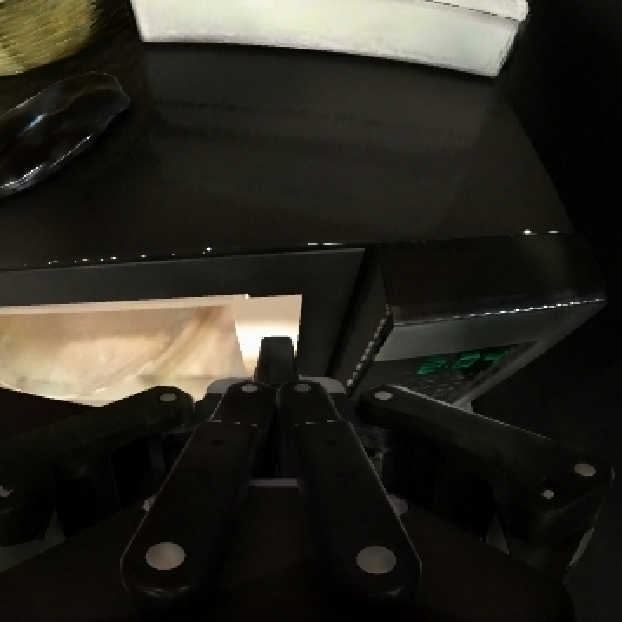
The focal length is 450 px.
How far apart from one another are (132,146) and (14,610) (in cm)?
17.3

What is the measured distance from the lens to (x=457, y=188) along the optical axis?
0.169 metres

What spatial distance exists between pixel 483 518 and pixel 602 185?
0.252 metres

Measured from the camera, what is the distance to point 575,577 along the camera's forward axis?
0.249 metres

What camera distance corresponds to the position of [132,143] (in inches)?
6.69

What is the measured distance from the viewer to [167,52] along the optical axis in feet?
0.656

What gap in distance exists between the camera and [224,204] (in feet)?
0.520

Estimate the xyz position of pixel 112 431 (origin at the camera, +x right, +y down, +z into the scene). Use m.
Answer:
(-0.039, 0.025, 0.082)

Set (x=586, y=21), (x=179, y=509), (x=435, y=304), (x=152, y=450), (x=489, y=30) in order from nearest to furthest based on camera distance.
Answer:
(x=179, y=509), (x=152, y=450), (x=435, y=304), (x=489, y=30), (x=586, y=21)

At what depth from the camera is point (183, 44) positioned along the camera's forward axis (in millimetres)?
204

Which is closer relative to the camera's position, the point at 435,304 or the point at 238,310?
the point at 435,304

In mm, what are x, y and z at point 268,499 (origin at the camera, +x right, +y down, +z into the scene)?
(-7, 32, 70)

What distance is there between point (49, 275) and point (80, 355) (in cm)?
25.4

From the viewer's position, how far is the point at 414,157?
0.574 ft

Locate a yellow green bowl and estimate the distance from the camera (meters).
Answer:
[21, 6], 0.138 meters

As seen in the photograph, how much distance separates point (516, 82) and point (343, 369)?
0.967 ft

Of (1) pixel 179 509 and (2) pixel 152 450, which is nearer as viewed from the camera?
(1) pixel 179 509

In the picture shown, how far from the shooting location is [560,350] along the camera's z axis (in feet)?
0.999
